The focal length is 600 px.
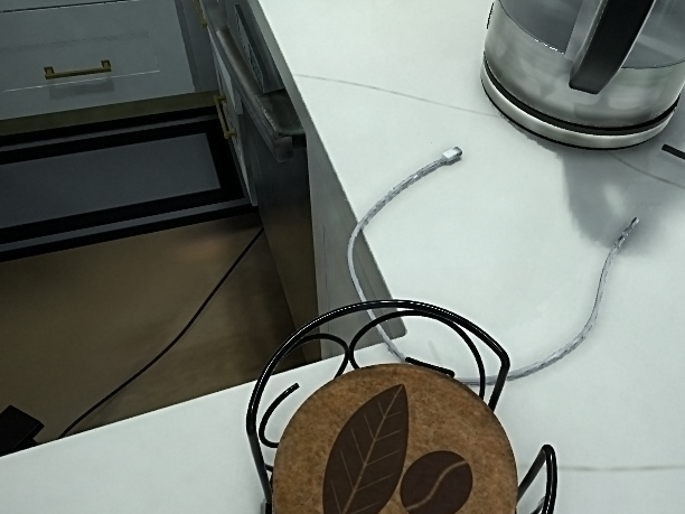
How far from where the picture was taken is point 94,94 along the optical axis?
167.9cm

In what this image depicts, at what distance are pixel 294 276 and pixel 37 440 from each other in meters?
0.655

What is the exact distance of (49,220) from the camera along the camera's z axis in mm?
1612

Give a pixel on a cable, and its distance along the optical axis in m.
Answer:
(597, 305), 0.341 m

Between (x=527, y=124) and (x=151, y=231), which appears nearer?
(x=527, y=124)

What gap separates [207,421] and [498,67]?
0.319 metres

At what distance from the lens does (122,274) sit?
151.0 cm

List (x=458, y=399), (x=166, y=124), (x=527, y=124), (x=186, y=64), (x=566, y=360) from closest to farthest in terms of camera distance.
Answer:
(x=458, y=399), (x=566, y=360), (x=527, y=124), (x=186, y=64), (x=166, y=124)

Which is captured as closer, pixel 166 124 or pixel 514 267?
pixel 514 267

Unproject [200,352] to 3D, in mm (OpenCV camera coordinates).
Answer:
(-312, 215, 1373)

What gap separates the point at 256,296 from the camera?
146.9cm

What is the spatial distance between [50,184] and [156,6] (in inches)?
21.30

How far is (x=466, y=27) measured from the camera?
1.753 ft

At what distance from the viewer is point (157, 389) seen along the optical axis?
131.6cm

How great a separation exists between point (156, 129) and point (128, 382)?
825 millimetres

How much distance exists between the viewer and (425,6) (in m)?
0.554

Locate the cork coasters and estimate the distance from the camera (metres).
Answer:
(424, 454), 0.238 metres

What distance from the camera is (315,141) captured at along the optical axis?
0.457 metres

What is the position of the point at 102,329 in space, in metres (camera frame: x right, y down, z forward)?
(-0.534, 0.167, 1.411)
